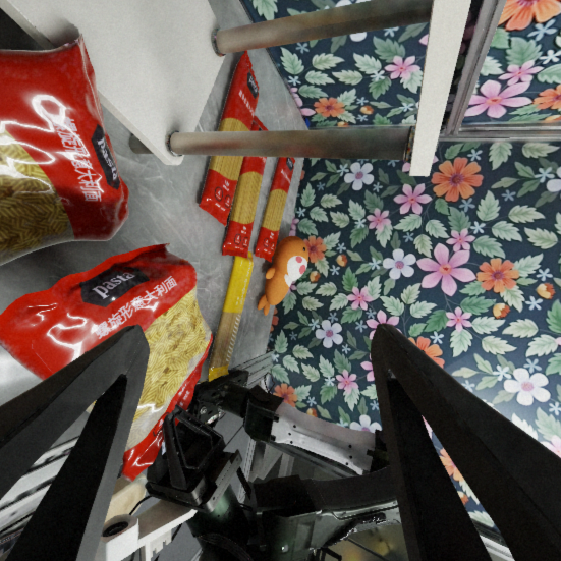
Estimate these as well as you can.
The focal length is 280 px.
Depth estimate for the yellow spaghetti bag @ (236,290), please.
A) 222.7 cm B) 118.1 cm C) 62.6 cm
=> C) 62.6 cm
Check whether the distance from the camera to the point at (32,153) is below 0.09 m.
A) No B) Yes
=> A) No
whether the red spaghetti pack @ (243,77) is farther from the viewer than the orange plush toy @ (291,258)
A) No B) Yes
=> A) No
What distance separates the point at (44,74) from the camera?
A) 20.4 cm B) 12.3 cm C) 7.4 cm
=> A) 20.4 cm
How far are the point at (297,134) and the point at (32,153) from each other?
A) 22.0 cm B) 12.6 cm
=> A) 22.0 cm
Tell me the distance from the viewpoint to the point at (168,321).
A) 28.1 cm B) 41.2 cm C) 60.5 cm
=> A) 28.1 cm
